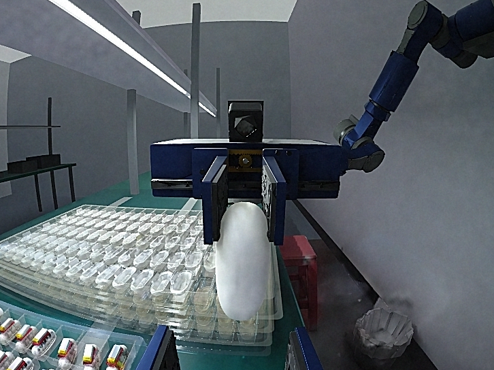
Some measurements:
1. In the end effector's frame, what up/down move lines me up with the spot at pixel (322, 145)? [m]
0.078 metres up
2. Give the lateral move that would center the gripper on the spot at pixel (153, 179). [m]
0.068 metres left
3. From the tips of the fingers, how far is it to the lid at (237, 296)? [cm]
approximately 2.6 centimetres
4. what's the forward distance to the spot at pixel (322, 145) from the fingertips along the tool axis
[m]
approximately 0.123 metres
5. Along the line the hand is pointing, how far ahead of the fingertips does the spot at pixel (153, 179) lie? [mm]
approximately 129 millimetres
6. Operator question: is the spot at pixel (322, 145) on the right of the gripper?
yes
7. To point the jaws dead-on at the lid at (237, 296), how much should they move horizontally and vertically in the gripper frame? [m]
0.002 metres right, 0.014 metres up
